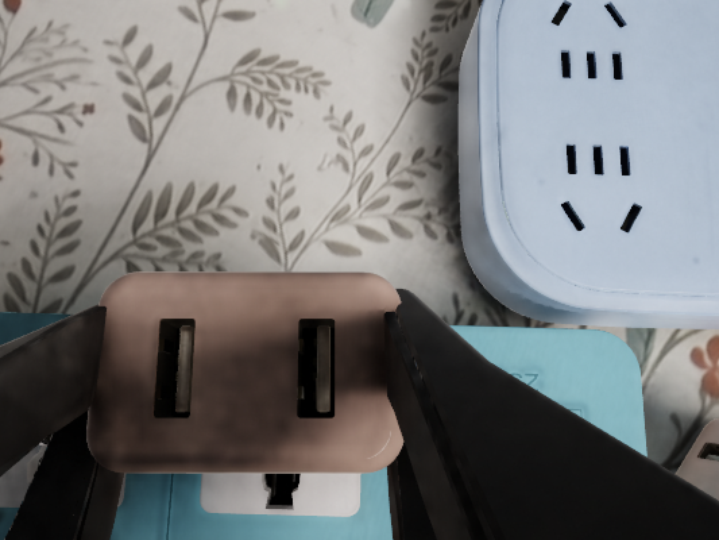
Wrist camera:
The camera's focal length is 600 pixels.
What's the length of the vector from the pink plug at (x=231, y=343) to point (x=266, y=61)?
Approximately 12.8cm
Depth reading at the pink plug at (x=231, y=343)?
Approximately 7.6cm
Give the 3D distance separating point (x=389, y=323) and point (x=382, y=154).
Approximately 11.2cm
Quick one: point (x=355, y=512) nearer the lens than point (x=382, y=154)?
Yep
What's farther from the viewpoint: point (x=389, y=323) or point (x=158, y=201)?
Point (x=158, y=201)
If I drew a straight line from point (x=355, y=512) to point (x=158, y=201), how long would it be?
Approximately 10.1cm
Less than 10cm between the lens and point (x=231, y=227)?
Nope
